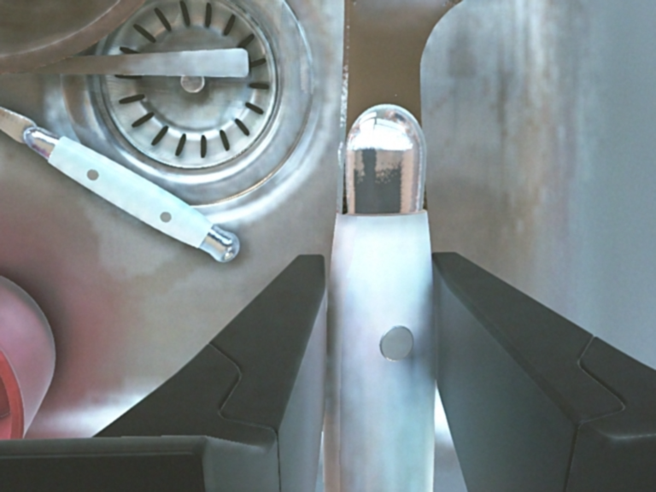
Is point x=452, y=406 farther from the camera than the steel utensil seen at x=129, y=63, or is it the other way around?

The steel utensil seen at x=129, y=63

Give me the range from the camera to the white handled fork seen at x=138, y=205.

31.4 cm

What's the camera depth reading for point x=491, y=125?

31.8 cm

